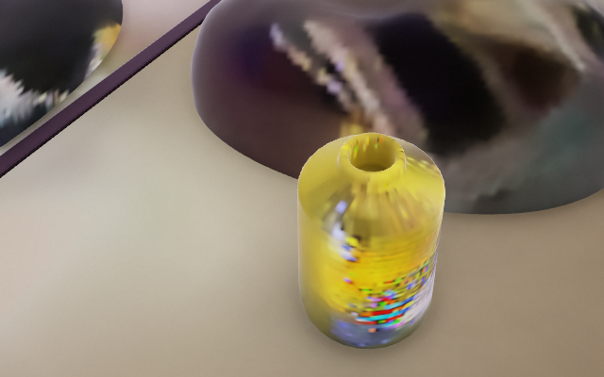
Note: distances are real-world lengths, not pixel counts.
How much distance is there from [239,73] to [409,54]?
0.110m

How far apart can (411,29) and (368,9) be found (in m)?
0.041

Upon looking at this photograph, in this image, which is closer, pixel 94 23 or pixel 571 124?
pixel 571 124

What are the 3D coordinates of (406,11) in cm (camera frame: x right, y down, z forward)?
(6.5, -11.1, 31.9)

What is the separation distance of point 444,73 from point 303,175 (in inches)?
4.81

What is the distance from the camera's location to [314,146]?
0.320 metres

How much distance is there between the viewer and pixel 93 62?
0.440 meters

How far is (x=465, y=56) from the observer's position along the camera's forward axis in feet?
0.972

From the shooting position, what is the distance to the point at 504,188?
0.987 feet

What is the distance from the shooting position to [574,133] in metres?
0.290

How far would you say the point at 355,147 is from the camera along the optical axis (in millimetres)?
217

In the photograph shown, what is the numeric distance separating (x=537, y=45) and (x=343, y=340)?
20.1 centimetres

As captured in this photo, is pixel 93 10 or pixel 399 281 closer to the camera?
pixel 399 281

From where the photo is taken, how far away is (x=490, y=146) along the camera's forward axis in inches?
11.42

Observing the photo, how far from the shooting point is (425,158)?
0.226 meters

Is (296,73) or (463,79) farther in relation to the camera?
(296,73)

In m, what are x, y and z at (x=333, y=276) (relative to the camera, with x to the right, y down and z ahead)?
(0.014, 0.039, 0.226)

